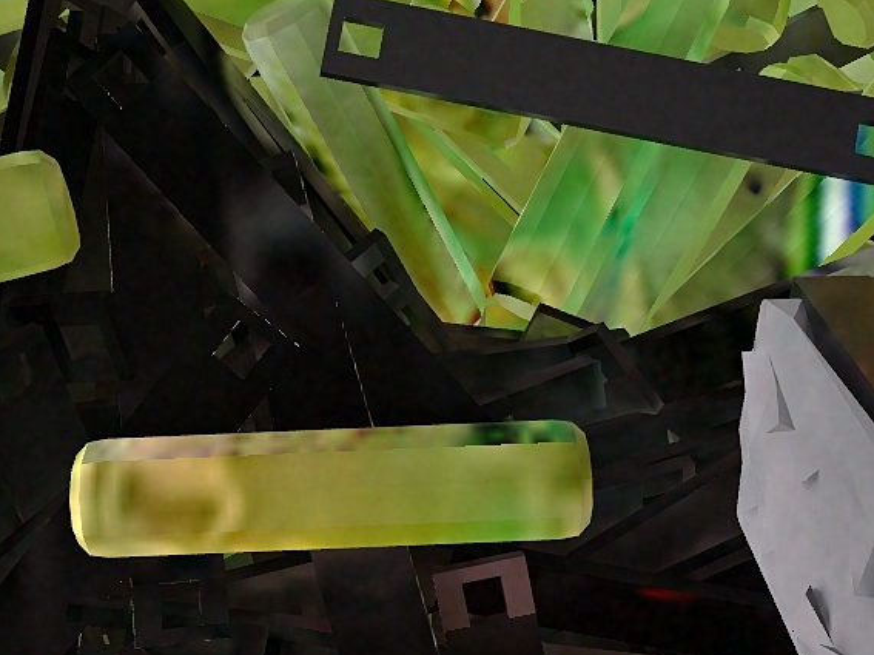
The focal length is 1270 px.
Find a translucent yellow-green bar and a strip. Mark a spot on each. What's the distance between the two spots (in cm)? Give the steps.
Translucent yellow-green bar: pixel (379, 464), depth ≈ 9.2 cm
Strip: pixel (489, 71), depth ≈ 11.3 cm
Offset in the image plane ≈ 3.4 cm
Depth offset = 11.3 − 9.2 = 2.1 cm
Distance = √(offset in the image plane² + depth offset²) = √(3.4² + 2.1²) = 4.0 cm
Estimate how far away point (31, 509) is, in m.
0.10
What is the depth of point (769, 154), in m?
0.11
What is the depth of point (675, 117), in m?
0.11
